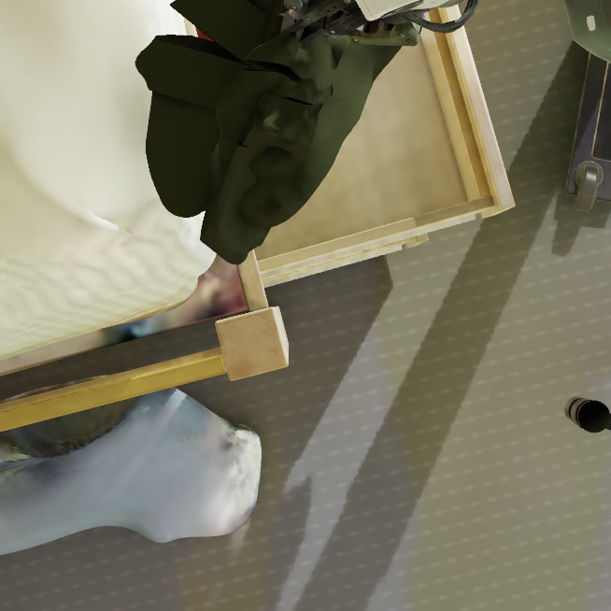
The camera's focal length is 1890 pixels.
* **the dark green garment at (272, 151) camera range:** 1.56 m.
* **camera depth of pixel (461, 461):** 2.95 m.
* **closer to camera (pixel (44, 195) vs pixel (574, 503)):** Pixel (44, 195).
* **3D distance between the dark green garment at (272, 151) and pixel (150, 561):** 1.49 m.
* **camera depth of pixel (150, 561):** 2.94 m.
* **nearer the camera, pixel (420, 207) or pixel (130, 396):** Pixel (130, 396).
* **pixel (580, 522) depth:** 2.95 m.
